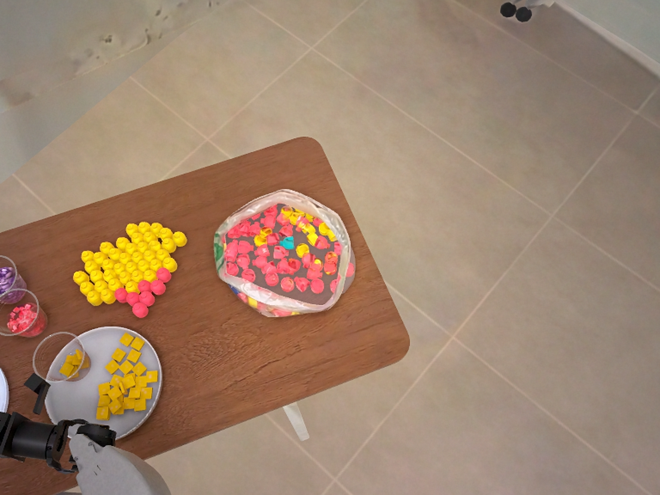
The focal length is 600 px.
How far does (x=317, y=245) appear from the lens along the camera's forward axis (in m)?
1.319

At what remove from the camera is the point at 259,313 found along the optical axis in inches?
50.27

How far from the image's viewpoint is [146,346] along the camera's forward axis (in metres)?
1.241

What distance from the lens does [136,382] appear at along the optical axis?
1.206 metres

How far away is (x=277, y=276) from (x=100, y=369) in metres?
0.409

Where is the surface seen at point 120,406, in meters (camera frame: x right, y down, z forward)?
(-0.412, 0.312, 1.178)

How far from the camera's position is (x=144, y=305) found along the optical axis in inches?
49.85

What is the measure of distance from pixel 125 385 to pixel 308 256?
457 millimetres

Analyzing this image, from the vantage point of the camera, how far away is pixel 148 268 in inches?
51.11

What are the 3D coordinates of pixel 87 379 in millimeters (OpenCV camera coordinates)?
(-493, 268, 1216)

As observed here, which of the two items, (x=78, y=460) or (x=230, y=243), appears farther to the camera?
(x=230, y=243)

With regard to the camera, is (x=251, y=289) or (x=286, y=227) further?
(x=286, y=227)

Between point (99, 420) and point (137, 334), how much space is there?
18.1cm

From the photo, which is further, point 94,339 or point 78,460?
point 94,339

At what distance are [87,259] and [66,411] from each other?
32.1 cm

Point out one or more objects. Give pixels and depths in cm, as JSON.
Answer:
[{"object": "white plate", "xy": [79, 406], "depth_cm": 119.4}, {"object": "clear plastic cup", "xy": [67, 344], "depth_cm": 120.5}]

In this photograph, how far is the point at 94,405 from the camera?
47.04 inches

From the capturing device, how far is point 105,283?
4.210 feet
